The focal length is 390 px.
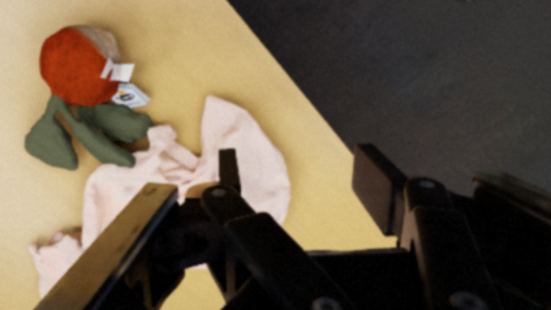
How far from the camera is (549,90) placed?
4.758 feet

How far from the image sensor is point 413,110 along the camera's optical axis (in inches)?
54.38

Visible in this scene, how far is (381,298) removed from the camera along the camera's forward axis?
8.6 centimetres

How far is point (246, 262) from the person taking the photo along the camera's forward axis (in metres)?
0.091

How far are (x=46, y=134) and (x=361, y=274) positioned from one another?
39.7cm

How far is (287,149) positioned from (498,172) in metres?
0.369

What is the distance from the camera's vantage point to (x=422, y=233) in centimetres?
9.8

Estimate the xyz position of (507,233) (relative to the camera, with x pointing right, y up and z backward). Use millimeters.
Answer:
(67, -23, -129)

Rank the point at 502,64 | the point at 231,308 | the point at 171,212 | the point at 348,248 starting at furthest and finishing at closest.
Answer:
the point at 502,64 > the point at 348,248 > the point at 171,212 > the point at 231,308

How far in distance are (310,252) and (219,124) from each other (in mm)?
355

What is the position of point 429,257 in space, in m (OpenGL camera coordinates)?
(0.032, -0.022, -0.090)

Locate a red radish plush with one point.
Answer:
[94, 65]

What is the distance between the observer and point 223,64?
43.2 centimetres

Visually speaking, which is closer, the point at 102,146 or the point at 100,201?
the point at 102,146

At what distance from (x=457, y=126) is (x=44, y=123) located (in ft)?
4.477

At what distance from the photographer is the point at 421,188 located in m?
0.128

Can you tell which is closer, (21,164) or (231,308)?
(231,308)

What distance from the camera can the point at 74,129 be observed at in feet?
1.256
